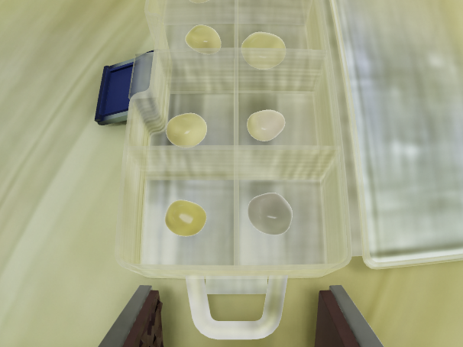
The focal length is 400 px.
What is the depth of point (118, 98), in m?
0.141
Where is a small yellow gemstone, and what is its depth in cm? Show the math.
Position in the image: (188, 222)
Opposite edges: (166, 212), (204, 225)
Span in pixels = √((204 - 166)² + (225 - 212)²) = 40 px
Physical span ≈ 1.3 cm
Depth = focal length × physical span / span in pixels = 400 × 1.3 / 40 = 13.0 cm
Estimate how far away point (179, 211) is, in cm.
12.3
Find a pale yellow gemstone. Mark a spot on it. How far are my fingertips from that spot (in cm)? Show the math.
Where the fingertips would meet: pixel (240, 322), depth ≈ 10.2 cm
Pale yellow gemstone: pixel (180, 130), depth ≈ 13.2 cm
Forward = object depth - fingertip depth = 13.2 - 10.2 = 3.0 cm
Right of the fingertips ≈ -2.0 cm
Down from the fingertips ≈ -5.5 cm
Straight-line distance = √(forward² + right² + down²) = √(3.0² + (-2.0)² + (-5.5)²) = 6.6 cm
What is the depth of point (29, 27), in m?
0.160
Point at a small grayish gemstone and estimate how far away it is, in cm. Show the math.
Position in the image: (275, 222)
Opposite edges: (247, 214), (292, 214)
Span in pixels = 292 - 247 = 45 px
Physical span ≈ 1.4 cm
Depth = focal length × physical span / span in pixels = 400 × 1.4 / 45 = 12.4 cm
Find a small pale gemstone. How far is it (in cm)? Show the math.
Position in the image: (269, 128)
Opposite edges: (246, 125), (284, 125)
Span in pixels = 284 - 246 = 38 px
Physical span ≈ 1.3 cm
Depth = focal length × physical span / span in pixels = 400 × 1.3 / 38 = 13.7 cm
